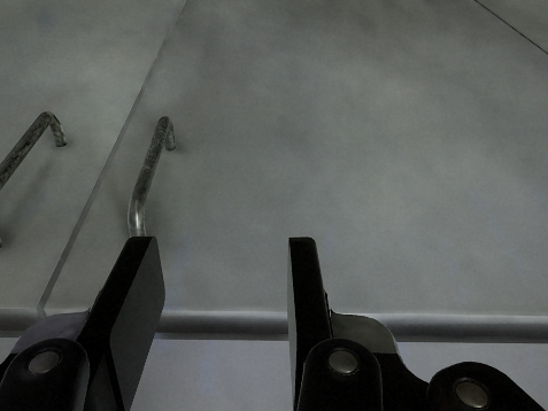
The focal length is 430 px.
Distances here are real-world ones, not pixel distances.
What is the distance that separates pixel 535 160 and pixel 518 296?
15.0 cm

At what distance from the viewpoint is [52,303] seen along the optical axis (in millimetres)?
204

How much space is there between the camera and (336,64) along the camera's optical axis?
1.473 ft

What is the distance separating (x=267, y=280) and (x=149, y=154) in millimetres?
102

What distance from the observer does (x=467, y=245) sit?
0.825 feet

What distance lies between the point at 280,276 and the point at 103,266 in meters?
0.09

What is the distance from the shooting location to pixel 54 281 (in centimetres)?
21.9

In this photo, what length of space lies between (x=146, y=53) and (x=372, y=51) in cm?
24.7

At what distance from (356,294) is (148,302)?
13.9 cm

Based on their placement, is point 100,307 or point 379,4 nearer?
point 100,307

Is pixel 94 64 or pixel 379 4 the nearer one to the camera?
pixel 94 64

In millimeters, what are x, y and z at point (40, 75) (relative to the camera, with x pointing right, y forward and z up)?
(-213, 389, 119)

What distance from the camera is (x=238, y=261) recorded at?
232 millimetres

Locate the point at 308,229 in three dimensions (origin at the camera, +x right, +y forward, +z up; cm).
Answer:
(2.0, 25.4, -1.4)

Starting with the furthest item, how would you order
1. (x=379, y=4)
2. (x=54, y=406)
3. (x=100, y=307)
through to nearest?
(x=379, y=4) → (x=100, y=307) → (x=54, y=406)

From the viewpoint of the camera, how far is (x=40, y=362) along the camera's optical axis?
68 mm

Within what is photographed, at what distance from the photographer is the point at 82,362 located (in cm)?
6.9

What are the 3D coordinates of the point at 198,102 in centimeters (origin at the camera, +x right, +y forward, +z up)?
(-6.5, 36.8, 8.8)

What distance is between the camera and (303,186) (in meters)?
0.29

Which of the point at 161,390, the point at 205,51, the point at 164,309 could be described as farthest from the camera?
the point at 205,51

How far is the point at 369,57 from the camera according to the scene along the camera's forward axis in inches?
18.46

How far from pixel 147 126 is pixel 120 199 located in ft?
0.29

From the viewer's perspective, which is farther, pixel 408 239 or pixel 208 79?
pixel 208 79
